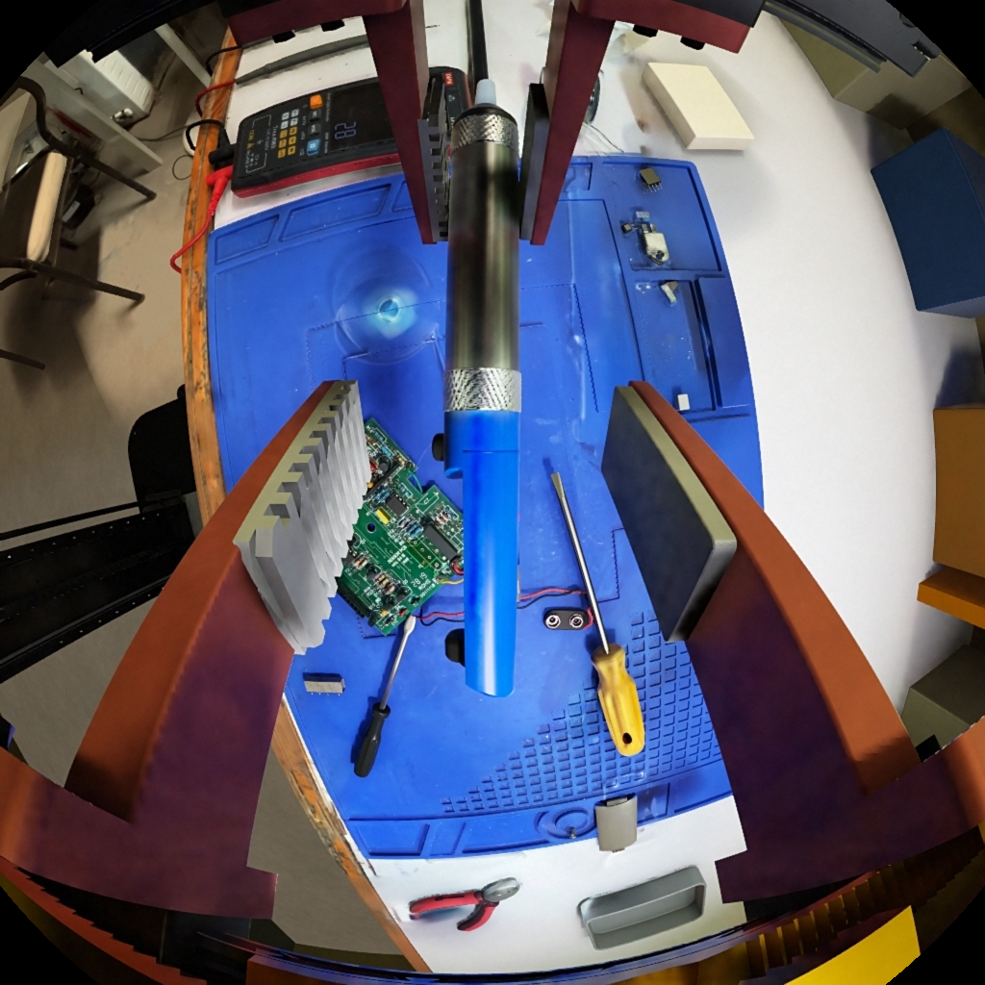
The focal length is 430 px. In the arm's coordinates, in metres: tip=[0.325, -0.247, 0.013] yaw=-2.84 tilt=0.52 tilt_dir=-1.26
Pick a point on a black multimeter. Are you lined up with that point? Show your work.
Black multimeter: at (314, 127)
Where the gripper would land: (485, 429)
Error right in the image ≈ -0.095 m
Error up in the image ≈ 0.180 m
Image right, in the arm's axes = (cos(yaw), sin(yaw)) = (cos(-2.84), sin(-2.84)) = (-0.955, -0.297)
Image up, in the arm's axes = (-sin(yaw), cos(yaw)) = (0.297, -0.955)
Move = error right × image right + error up × image up = -0.095 × (-0.955, -0.297) + 0.180 × (0.297, -0.955) = (0.144, -0.144) m
Target = tip + move = (0.325, -0.247) + (0.144, -0.144) = (0.469, -0.391) m
Distance to move = √(0.144² + (-0.144)²) = 0.204 m
Lined up (within 0.02 m)? 0.204 ≥ 0.02, so no
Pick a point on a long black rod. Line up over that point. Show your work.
Long black rod: at (480, 54)
Where the gripper would land: (485, 429)
Error right in the image ≈ -0.001 m
Error up in the image ≈ 0.244 m
Image right, in the arm's axes = (cos(yaw), sin(yaw)) = (cos(-2.84), sin(-2.84)) = (-0.955, -0.297)
Image up, in the arm's axes = (-sin(yaw), cos(yaw)) = (0.297, -0.955)
Move = error right × image right + error up × image up = -0.001 × (-0.955, -0.297) + 0.244 × (0.297, -0.955) = (0.073, -0.233) m
Target = tip + move = (0.325, -0.247) + (0.073, -0.233) = (0.398, -0.480) m
Distance to move = √(0.073² + (-0.233)²) = 0.244 m
Lined up already (within 0.02 m)? 0.244 ≥ 0.02, so no
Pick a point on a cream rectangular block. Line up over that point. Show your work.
Cream rectangular block: at (705, 106)
Where the gripper would land: (485, 429)
Error right in the image ≈ 0.140 m
Error up in the image ≈ 0.219 m
Image right, in the arm's axes = (cos(yaw), sin(yaw)) = (cos(-2.84), sin(-2.84)) = (-0.955, -0.297)
Image up, in the arm's axes = (-sin(yaw), cos(yaw)) = (0.297, -0.955)
Move = error right × image right + error up × image up = 0.140 × (-0.955, -0.297) + 0.219 × (0.297, -0.955) = (-0.069, -0.251) m
Target = tip + move = (0.325, -0.247) + (-0.069, -0.251) = (0.256, -0.498) m
Distance to move = √((-0.069)² + (-0.251)²) = 0.260 m
Lined up already (within 0.02 m)? 0.260 ≥ 0.02, so no
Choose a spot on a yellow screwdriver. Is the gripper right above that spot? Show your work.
Yellow screwdriver: at (627, 726)
Where the gripper would land: (485, 429)
Error right in the image ≈ 0.079 m
Error up in the image ≈ -0.156 m
Image right, in the arm's axes = (cos(yaw), sin(yaw)) = (cos(-2.84), sin(-2.84)) = (-0.955, -0.297)
Image up, in the arm's axes = (-sin(yaw), cos(yaw)) = (0.297, -0.955)
Move = error right × image right + error up × image up = 0.079 × (-0.955, -0.297) + (-0.156) × (0.297, -0.955) = (-0.122, 0.126) m
Target = tip + move = (0.325, -0.247) + (-0.122, 0.126) = (0.203, -0.121) m
Distance to move = √((-0.122)² + 0.126²) = 0.175 m
Lined up (within 0.02 m)? 0.175 ≥ 0.02, so no
